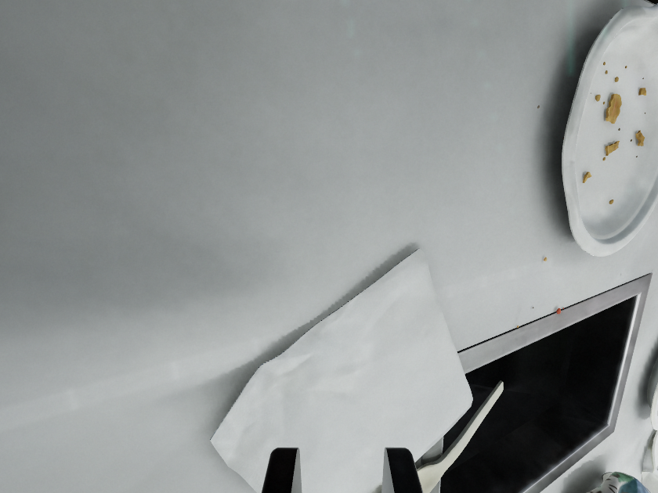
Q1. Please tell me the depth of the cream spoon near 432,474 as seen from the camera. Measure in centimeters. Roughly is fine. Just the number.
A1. 20

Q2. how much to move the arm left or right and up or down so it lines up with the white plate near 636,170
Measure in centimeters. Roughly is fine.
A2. right: 22, up: 8

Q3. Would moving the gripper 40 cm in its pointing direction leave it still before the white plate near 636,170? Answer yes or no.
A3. no

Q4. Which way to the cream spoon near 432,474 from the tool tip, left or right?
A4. right

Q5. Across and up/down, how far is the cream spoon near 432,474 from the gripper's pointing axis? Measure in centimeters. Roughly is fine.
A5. right: 6, down: 10

